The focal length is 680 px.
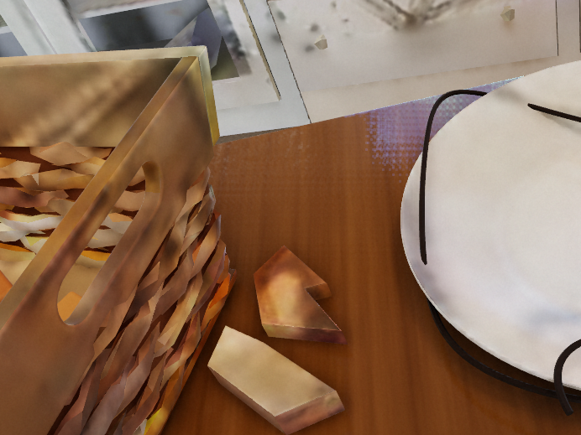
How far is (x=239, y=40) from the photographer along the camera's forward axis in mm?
1675

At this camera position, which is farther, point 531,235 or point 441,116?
point 441,116

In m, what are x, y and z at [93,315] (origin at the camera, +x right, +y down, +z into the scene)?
(-0.070, 0.035, 0.253)

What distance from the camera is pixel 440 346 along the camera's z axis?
0.31 meters

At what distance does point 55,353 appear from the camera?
236 mm

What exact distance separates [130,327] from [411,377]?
4.88 inches

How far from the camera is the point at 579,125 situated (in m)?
0.37

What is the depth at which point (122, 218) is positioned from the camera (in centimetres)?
37.7

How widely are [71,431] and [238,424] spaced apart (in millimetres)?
86

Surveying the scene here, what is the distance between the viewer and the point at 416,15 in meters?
1.55

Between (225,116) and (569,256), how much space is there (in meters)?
1.62

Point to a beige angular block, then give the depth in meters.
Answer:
[278,404], 0.293 meters

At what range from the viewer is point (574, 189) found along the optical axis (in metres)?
0.34

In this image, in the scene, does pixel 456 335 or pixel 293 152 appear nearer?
pixel 456 335

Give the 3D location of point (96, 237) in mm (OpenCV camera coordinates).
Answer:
(-107, 11, 393)

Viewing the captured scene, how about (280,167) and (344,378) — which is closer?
(344,378)

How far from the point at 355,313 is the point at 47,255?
16.0 centimetres

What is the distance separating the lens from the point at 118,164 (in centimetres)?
25.4
